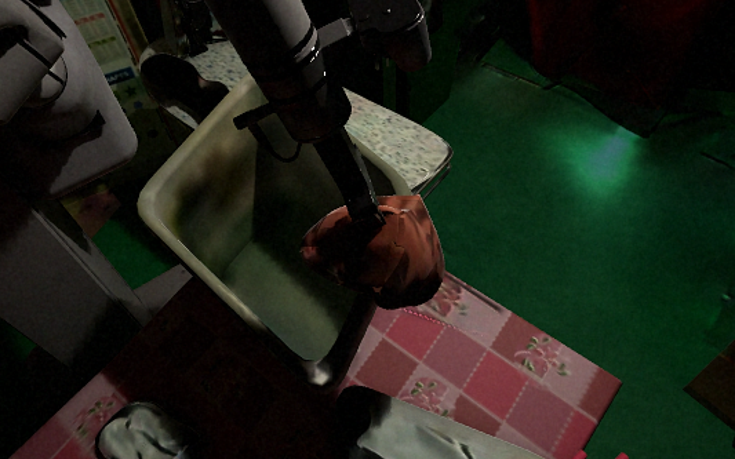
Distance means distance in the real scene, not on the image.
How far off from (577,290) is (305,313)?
112.8 centimetres

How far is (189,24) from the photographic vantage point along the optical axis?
103.3 cm

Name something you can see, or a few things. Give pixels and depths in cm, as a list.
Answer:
- reddish-brown cloth (337, 248): 57.1 cm

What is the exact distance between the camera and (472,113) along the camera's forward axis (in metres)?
2.207

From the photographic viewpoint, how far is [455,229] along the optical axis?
187.0 cm

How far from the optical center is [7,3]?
0.427 meters

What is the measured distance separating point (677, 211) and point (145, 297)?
1.761 m

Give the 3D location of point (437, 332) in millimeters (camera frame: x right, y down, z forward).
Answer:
(115, 171, 878)

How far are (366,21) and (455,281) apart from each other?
62.2 centimetres

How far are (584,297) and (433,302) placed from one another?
98.3cm

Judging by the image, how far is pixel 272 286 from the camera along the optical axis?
922 millimetres

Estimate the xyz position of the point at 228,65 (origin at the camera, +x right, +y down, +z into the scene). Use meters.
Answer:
(-0.364, -0.429, 1.353)

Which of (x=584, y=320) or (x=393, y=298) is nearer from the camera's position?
(x=393, y=298)

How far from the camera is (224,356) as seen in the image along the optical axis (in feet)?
2.857

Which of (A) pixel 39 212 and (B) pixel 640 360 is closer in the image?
(A) pixel 39 212

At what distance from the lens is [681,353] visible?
158.3cm

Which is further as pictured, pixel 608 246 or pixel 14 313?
pixel 608 246

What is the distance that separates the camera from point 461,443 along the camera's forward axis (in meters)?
0.733
